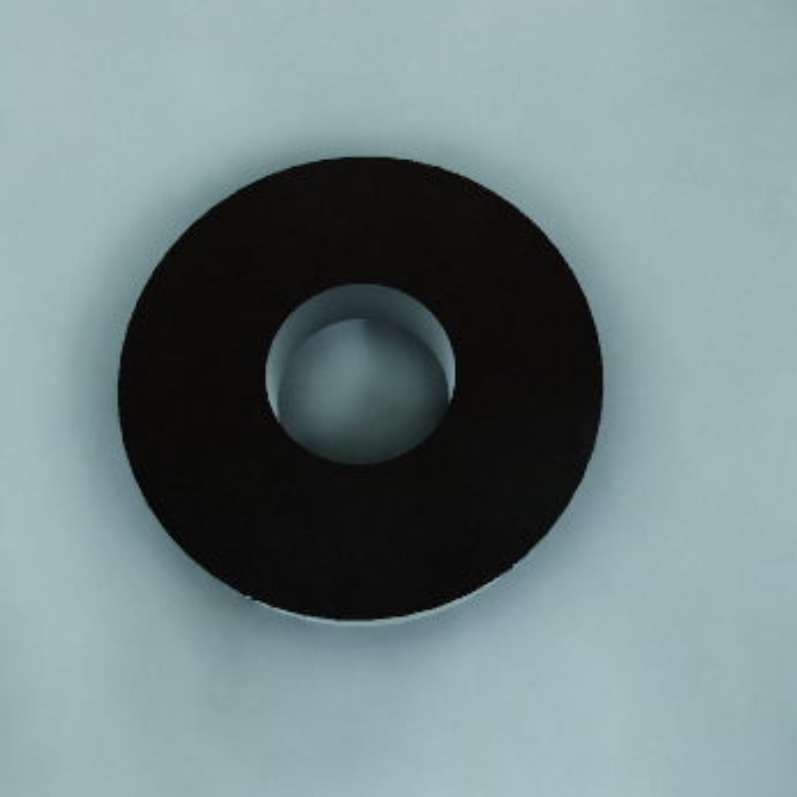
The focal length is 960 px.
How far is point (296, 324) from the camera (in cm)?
17.0
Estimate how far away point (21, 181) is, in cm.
19.1
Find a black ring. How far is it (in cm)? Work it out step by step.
Position in the image: (463, 481)
Edges: (190, 558), (530, 219)
Size in the image = √((530 − 190)² + (558 − 219)²) = 480 px
Real size ≈ 8.1 cm
Distance from the camera = focal length × real size ÷ size in the image = 960 × 8.1 ÷ 480 = 16.2 cm
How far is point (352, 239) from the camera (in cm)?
16.8
